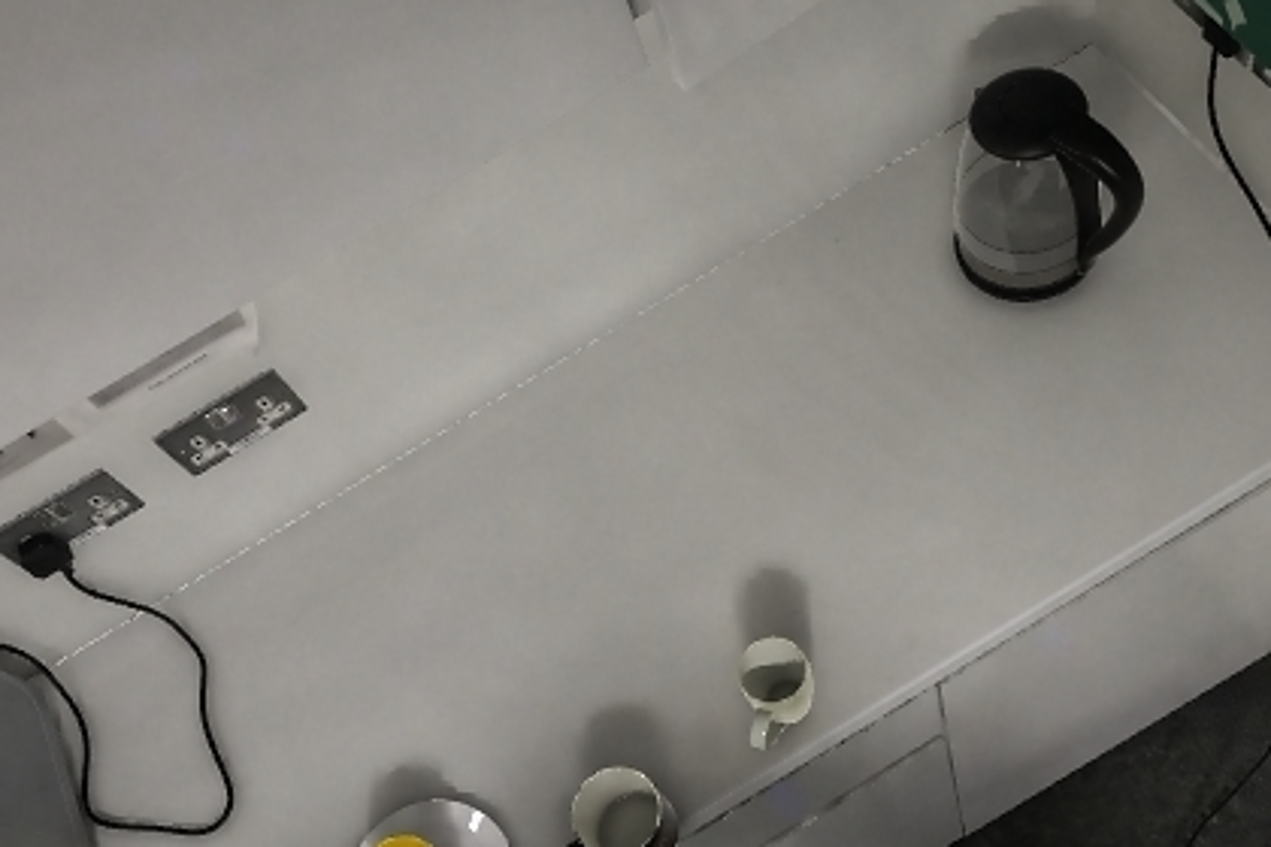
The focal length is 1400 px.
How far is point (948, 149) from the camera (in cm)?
169.4
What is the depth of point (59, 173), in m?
0.83
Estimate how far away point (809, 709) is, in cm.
144.9
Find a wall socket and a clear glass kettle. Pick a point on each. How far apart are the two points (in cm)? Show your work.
Wall socket: at (89, 506), depth ≈ 148.8 cm
Clear glass kettle: at (1018, 237), depth ≈ 148.7 cm
Difference across the image ≈ 102.9 cm
Depth difference = 148.8 − 148.7 = 0.1 cm
Distance = √(difference across the image² + depth difference²) = √(102.9² + 0.1²) = 102.9 cm
